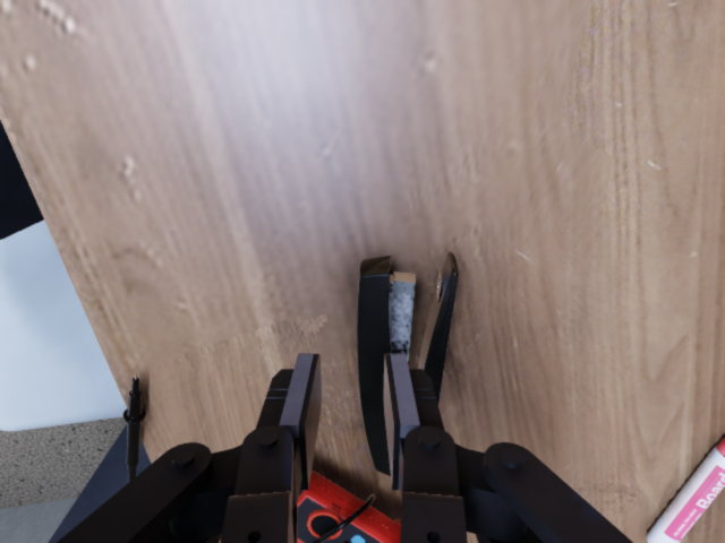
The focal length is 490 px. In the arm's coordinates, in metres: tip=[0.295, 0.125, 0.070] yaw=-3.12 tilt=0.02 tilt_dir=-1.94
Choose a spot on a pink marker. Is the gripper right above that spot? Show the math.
Pink marker: at (689, 508)
Where the gripper would land: (355, 238)
Offset right in the image: about 0.247 m
Offset up in the image: about -0.204 m
Image right, in the arm's axes = (cos(yaw), sin(yaw)) = (cos(-3.12), sin(-3.12)) = (-1.000, -0.022)
Image up, in the arm's axes = (-sin(yaw), cos(yaw)) = (0.022, -1.000)
Move = offset right * image right + offset up * image up = 0.247 * (-1.000, -0.022) + (-0.204) * (0.022, -1.000) = (-0.251, 0.199) m
Goal = tip + move = (0.295, 0.125) + (-0.251, 0.199) = (0.044, 0.324) m
Length of the move = sqrt((-0.251)^2 + 0.199^2) = 0.320 m
Lined up (within 0.02 m)? 0.320 >= 0.02, so no
